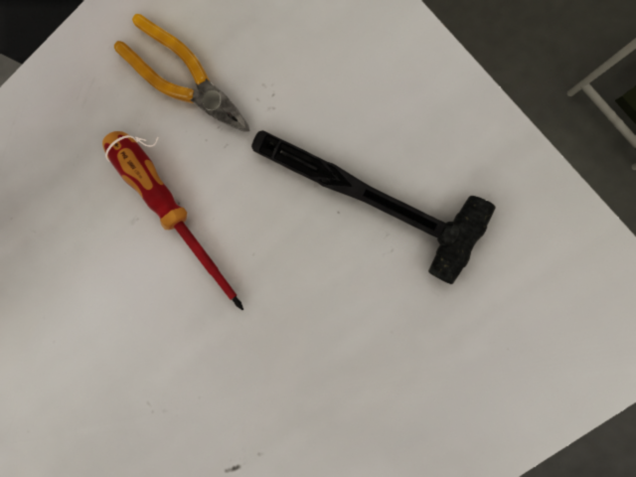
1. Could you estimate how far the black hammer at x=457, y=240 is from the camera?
275 millimeters
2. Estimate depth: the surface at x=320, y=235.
320 millimeters
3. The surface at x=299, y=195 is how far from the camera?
323 millimeters
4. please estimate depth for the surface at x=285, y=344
325 millimeters
